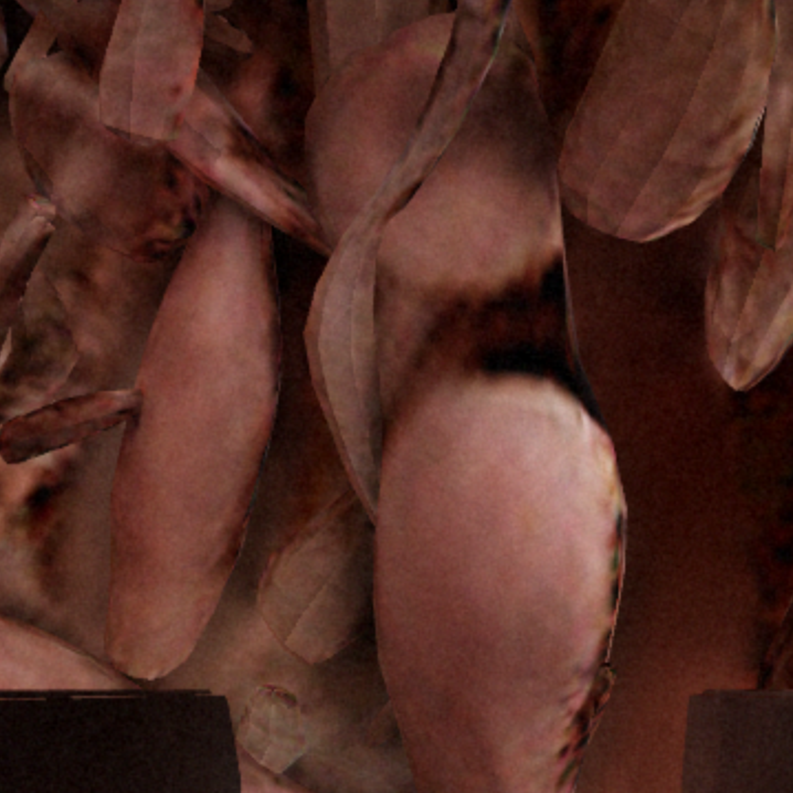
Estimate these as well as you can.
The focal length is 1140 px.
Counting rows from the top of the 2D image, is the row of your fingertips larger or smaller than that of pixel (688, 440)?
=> larger
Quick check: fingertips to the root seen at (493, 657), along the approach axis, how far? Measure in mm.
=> approx. 8 millimeters
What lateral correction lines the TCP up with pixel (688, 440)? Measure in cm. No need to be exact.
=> right by 2 centimeters
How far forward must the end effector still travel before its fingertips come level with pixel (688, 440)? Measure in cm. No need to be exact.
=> approx. 3 centimeters
